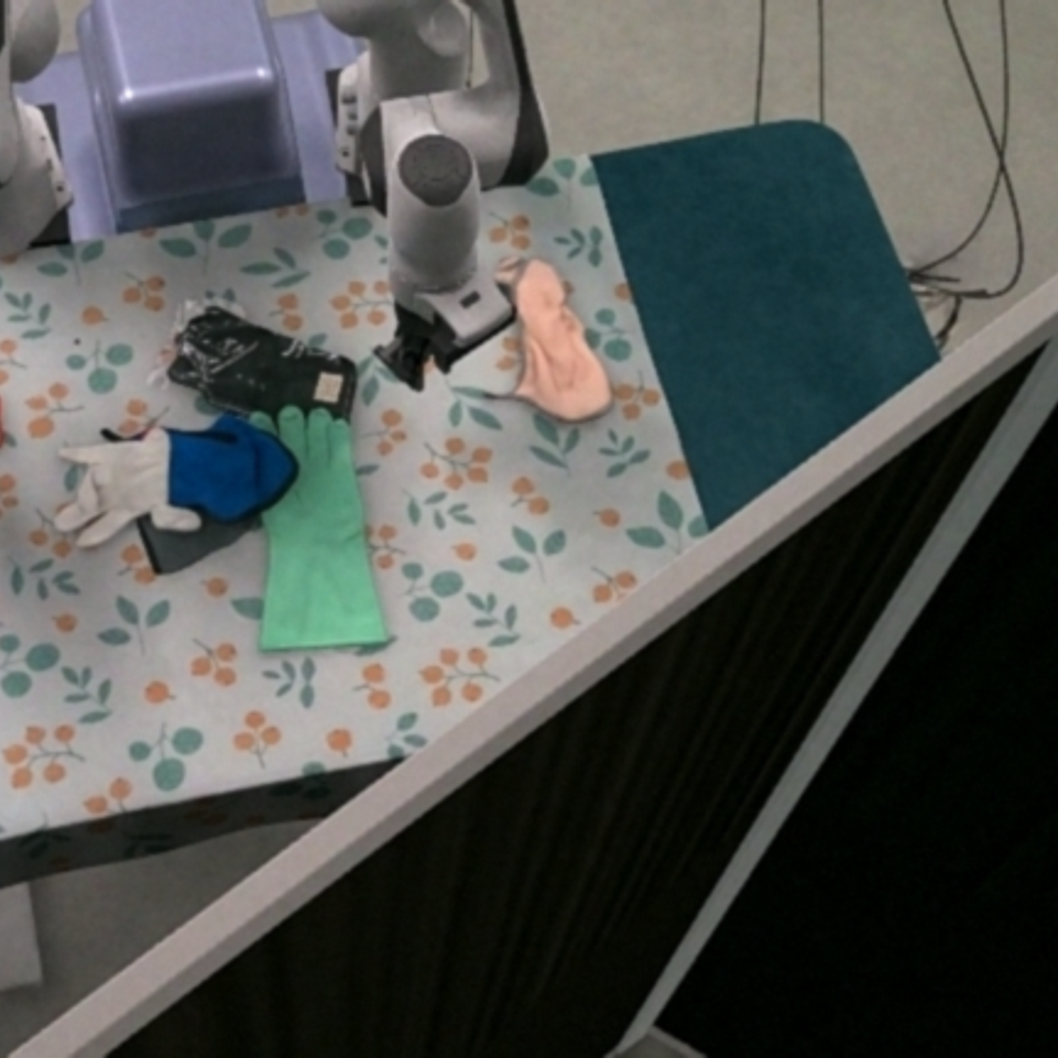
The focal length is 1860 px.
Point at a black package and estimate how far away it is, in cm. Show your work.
Position in the image: (233, 375)
Edges: (170, 335), (353, 399)
Span in the image = sqrt((353 - 170)**2 + (399 - 335)**2) = 194 px
True span ~ 22.3 cm
Depth = focal length * true span / span in the image = 1860 * 22.3 / 194 = 213.8 cm
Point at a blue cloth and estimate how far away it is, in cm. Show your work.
Position in the image: (253, 481)
Edges: (169, 477), (298, 461)
Span in the image = sqrt((298 - 169)**2 + (477 - 461)**2) = 130 px
True span ~ 14.1 cm
Depth = focal length * true span / span in the image = 1860 * 14.1 / 130 = 201.7 cm
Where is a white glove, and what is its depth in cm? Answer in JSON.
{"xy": [116, 466], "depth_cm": 201.3}
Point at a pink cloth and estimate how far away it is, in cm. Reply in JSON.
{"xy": [569, 373], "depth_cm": 207.2}
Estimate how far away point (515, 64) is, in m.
1.728
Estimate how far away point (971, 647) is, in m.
1.285
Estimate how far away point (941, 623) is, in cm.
128.1
